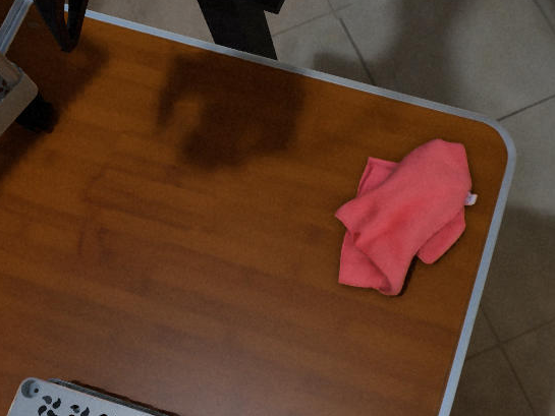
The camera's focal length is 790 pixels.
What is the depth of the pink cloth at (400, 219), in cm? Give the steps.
True span: about 17.7 cm
Endpoints: (361, 286), (446, 142)
Span in pixels = sqrt((446 - 361)^2 + (286 - 142)^2) = 167 px
Distance from the camera = focal length * true span / span in pixels = 790 * 17.7 / 167 = 83.7 cm
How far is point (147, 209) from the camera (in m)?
0.842
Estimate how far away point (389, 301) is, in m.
0.795
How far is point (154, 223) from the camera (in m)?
0.836
